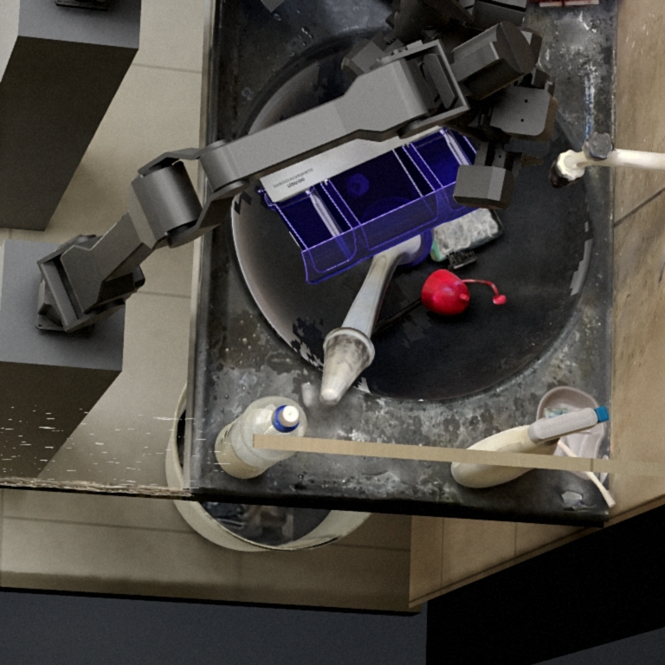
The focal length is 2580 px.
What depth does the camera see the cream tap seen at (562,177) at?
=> 2.8 m
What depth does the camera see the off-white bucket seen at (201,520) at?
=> 3.6 m
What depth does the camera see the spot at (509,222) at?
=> 3.2 m
